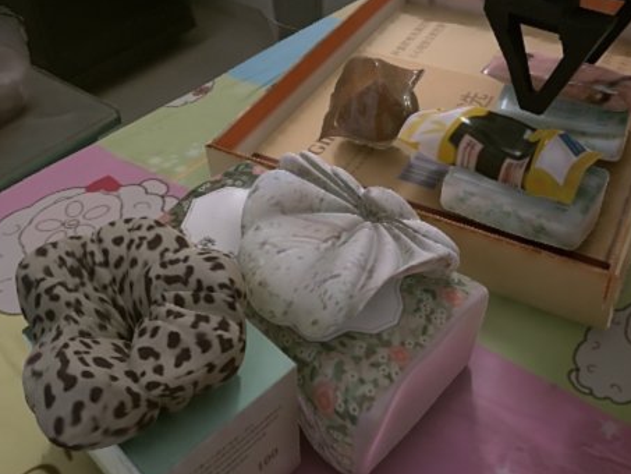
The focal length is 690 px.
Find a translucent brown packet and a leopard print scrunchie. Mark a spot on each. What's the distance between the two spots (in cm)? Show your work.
Translucent brown packet: pixel (386, 87), depth ≈ 41.9 cm
Leopard print scrunchie: pixel (113, 354), depth ≈ 23.7 cm
Difference across the image ≈ 18.2 cm
Depth difference = 41.9 - 23.7 = 18.2 cm
Distance = √(difference across the image² + depth difference²) = √(18.2² + 18.2²) = 25.7 cm
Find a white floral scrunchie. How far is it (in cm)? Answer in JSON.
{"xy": [323, 222], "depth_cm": 29.4}
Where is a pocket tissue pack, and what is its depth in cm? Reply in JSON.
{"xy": [555, 226], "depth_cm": 36.8}
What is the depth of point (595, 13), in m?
0.367
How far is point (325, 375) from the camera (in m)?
0.267
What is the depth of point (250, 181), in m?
0.354
